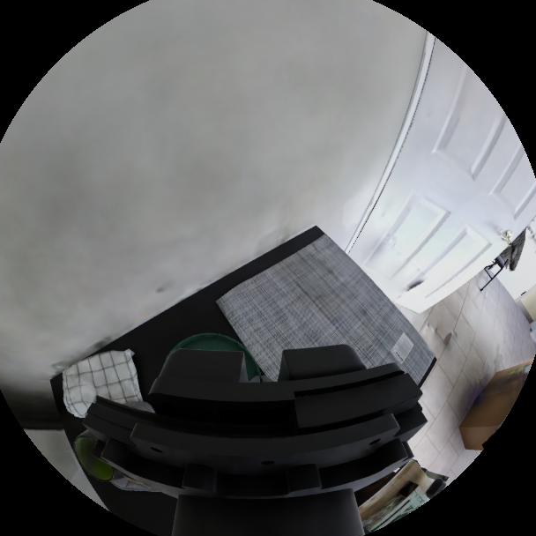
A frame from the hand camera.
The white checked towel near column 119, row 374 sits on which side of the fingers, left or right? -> Confirmed: left.
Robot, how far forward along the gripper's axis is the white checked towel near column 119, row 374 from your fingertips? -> About 11.1 centimetres along the axis.
